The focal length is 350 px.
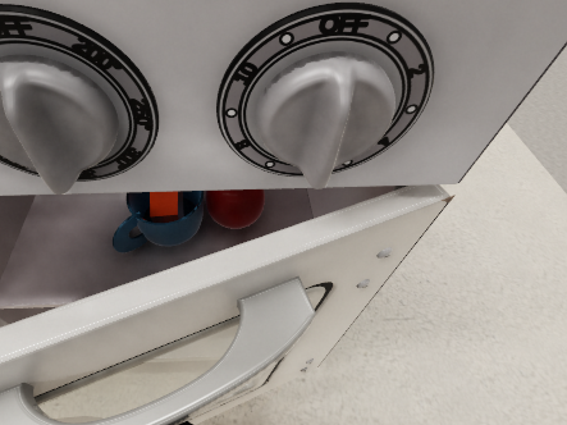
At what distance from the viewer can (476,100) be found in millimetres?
108

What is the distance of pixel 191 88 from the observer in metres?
0.09

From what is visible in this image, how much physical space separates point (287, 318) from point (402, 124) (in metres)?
0.08

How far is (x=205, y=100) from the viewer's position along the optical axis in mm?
93

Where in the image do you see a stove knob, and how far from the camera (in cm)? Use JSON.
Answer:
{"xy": [83, 92], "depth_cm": 7.6}

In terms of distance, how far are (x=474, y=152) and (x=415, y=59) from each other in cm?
5.2

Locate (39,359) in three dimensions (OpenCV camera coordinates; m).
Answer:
(-0.075, 0.044, 0.104)

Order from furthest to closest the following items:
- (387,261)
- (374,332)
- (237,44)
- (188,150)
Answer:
1. (374,332)
2. (387,261)
3. (188,150)
4. (237,44)

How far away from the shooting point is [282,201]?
0.30 meters

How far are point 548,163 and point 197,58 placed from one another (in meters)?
0.86

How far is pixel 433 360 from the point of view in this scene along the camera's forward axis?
0.52 m

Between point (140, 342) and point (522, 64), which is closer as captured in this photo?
point (522, 64)

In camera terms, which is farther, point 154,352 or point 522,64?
point 154,352

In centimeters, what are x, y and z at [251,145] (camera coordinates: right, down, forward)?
(-1.1, -2.2, 10.8)

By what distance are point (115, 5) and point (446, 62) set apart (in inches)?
3.29

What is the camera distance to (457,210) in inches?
26.19

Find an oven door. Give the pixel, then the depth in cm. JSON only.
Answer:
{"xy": [91, 359], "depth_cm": 12.1}

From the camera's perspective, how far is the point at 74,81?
2.94 inches

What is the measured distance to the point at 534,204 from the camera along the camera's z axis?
695mm
